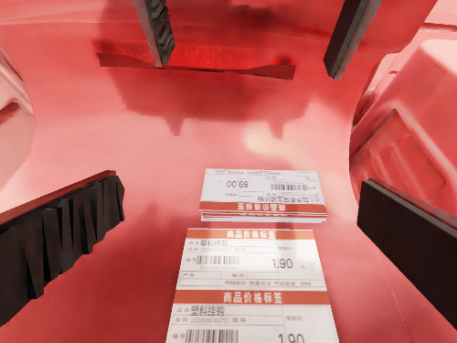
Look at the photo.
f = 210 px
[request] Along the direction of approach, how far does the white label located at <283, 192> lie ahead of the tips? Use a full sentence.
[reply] Measured along the approach axis, the fingertips are short of the white label located at <283, 192> by 3.1 inches.
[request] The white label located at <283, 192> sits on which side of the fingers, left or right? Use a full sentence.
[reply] To reach the white label located at <283, 192>, the hand has to go right.
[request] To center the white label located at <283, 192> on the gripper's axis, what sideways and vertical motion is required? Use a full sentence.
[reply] To line the gripper up with the white label located at <283, 192> in its own frame, it should move 1.3 inches right and 1.1 inches down.
